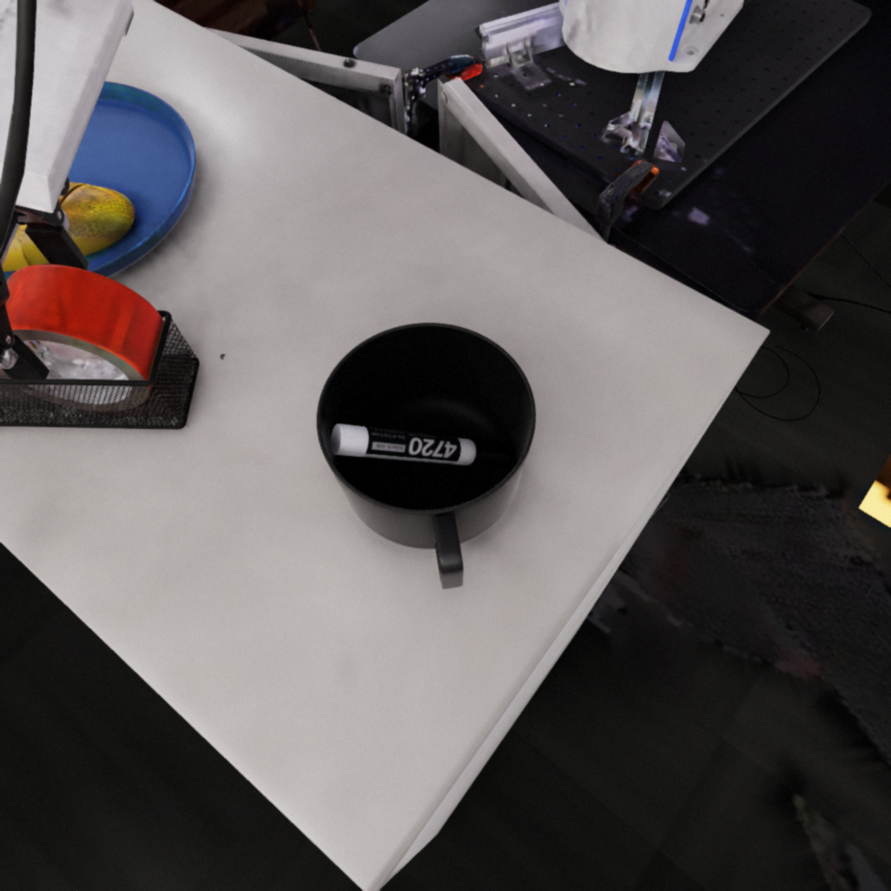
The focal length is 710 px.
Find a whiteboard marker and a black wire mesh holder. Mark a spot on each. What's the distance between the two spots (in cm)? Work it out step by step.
Whiteboard marker: at (357, 447), depth ≈ 42.0 cm
Black wire mesh holder: at (141, 384), depth ≈ 45.6 cm
Difference across the image ≈ 14.8 cm
Depth difference = 45.6 − 42.0 = 3.6 cm
Total distance = √(difference across the image² + depth difference²) = √(14.8² + 3.6²) = 15.2 cm
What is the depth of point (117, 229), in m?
0.58
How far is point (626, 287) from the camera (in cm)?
56.0
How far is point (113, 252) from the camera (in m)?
0.58
